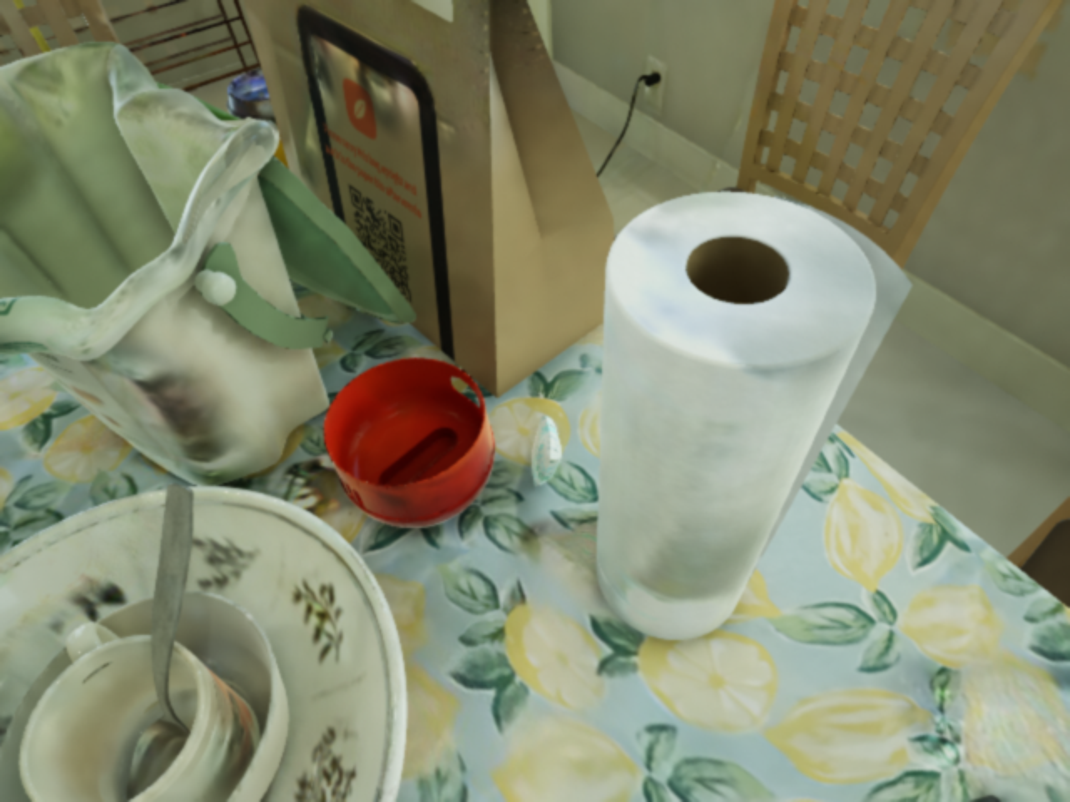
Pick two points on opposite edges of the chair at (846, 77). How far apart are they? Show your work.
Physical size ≈ 35.6 cm
Endpoints: (766, 43), (977, 133)
Size in pixels = √((977 − 766)² + (133 − 43)²) = 229 px
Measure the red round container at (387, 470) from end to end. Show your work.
Physical size ≈ 13.4 cm
Endpoints: (386, 362), (435, 524)
Size in pixels = √((435 − 386)² + (524 − 362)²) = 169 px
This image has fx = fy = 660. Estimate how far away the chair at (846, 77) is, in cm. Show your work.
Depth = focal length × physical size / size in pixels = 660 × 35.6 / 229 = 102.6 cm
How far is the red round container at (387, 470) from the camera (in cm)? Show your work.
Depth = focal length × physical size / size in pixels = 660 × 13.4 / 169 = 52.3 cm
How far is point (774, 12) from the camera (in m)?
1.04
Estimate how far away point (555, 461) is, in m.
0.46
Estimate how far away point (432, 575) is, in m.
0.48
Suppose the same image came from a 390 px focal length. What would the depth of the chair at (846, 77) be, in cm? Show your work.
Depth = focal length × physical size / size in pixels = 390 × 35.6 / 229 = 60.6 cm
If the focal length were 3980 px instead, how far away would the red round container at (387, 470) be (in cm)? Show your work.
Depth = focal length × physical size / size in pixels = 3980 × 13.4 / 169 = 315.6 cm
